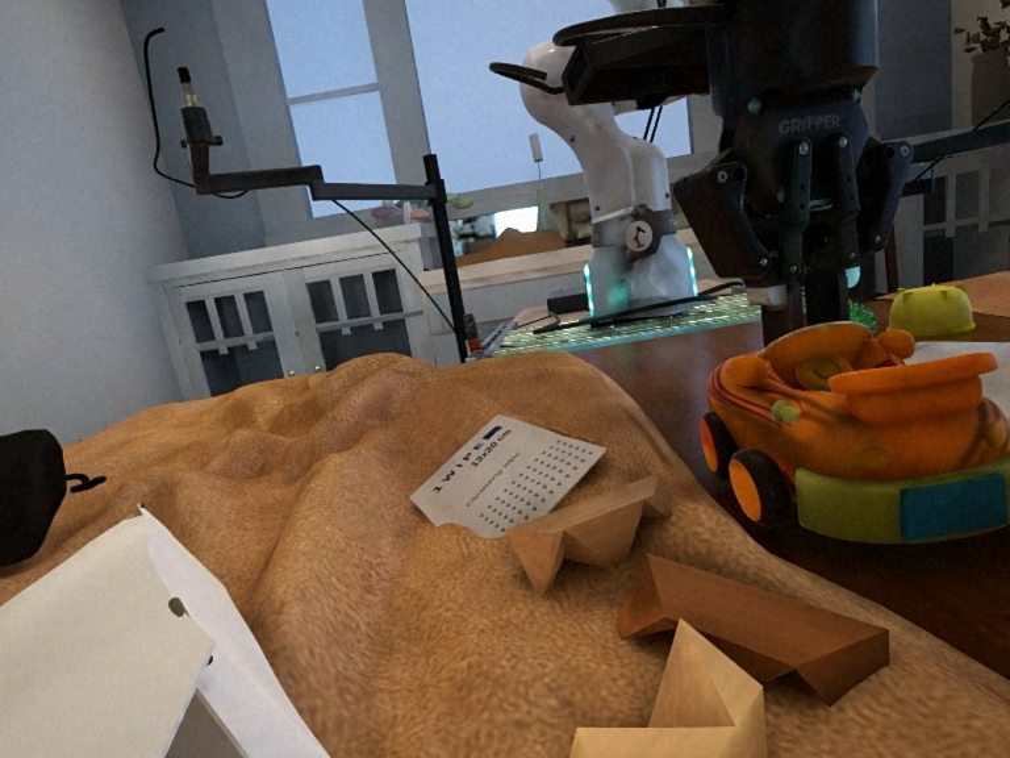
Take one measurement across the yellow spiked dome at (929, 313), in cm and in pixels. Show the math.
Real size ~ 4.2 cm
Opposite edges: (928, 286), (931, 335)
Size in the image = sqrt((931 - 928)**2 + (335 - 286)**2) = 49 px
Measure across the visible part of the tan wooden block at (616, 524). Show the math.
Real size ~ 5.4 cm
Opposite edges: (522, 564), (669, 503)
Size in the image = sqrt((669 - 522)**2 + (564 - 503)**2) = 159 px
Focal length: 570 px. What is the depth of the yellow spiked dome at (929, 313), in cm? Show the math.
Distance from the camera = focal length * real size / size in the image = 570 * 4.2 / 49 = 48.9 cm
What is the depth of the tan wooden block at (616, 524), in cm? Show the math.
Distance from the camera = focal length * real size / size in the image = 570 * 5.4 / 159 = 19.4 cm
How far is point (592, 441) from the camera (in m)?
0.254
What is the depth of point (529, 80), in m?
0.372
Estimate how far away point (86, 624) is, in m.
0.079
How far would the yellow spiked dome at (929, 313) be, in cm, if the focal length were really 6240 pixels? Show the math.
Distance from the camera = focal length * real size / size in the image = 6240 * 4.2 / 49 = 534.9 cm
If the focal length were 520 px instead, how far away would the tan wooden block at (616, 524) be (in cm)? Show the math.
Distance from the camera = focal length * real size / size in the image = 520 * 5.4 / 159 = 17.7 cm
